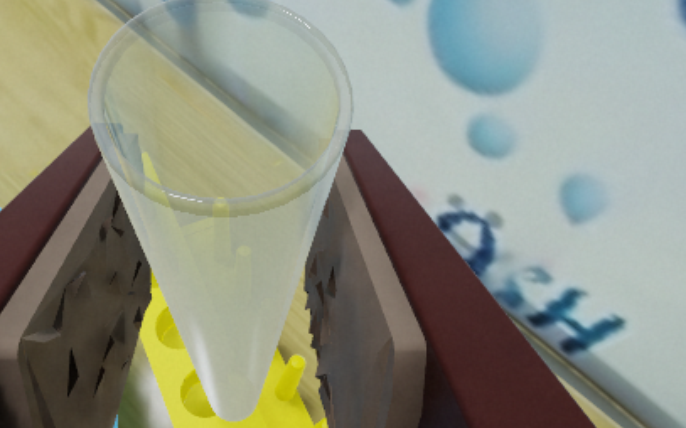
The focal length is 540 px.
Give me the range from the camera to the clear test tube at (171,107). A rough figure will do. Answer: 5 centimeters
From the camera, how far is the spot at (53,125)? A rough figure will do. Answer: 37 centimeters
At what distance from the camera does the spot at (413,329) appear? A rough figure will do. Answer: 3 centimeters
If you stretched a string from the spot at (413,329) straight to the clear test tube at (171,107), how long would it be? A rough figure will do. Answer: 3 centimeters
